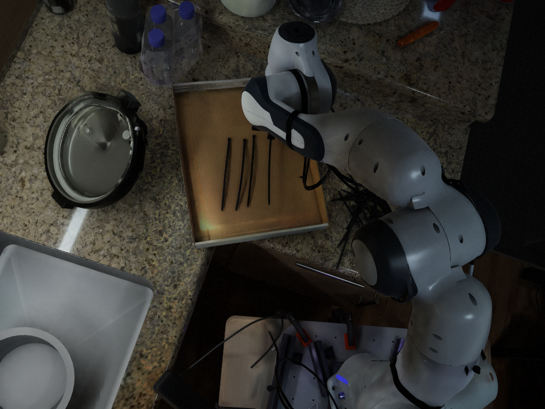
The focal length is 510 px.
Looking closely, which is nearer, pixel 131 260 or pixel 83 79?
pixel 131 260

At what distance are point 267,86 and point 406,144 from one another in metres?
0.317

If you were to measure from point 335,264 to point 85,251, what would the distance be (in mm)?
585

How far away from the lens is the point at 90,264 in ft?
4.144

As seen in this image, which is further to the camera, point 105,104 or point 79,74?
point 79,74

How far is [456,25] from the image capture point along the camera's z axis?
133.8 cm

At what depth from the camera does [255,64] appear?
1.346 metres

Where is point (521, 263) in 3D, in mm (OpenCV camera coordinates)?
(1111, 263, 2264)

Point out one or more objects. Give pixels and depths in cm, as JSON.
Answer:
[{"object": "black zip ties", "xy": [384, 204], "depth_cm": 127.6}]

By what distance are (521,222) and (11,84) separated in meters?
2.112

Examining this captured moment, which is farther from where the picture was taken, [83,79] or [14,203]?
[83,79]

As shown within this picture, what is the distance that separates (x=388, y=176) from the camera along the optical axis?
2.268 ft

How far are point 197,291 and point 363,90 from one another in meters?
0.677

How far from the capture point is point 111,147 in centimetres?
115.8

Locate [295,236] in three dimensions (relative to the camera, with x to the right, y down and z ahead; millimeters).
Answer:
(57, 78, 1242)

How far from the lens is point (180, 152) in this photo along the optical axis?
3.984 feet

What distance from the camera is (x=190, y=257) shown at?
3.900 feet

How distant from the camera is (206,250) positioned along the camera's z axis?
1.199 meters
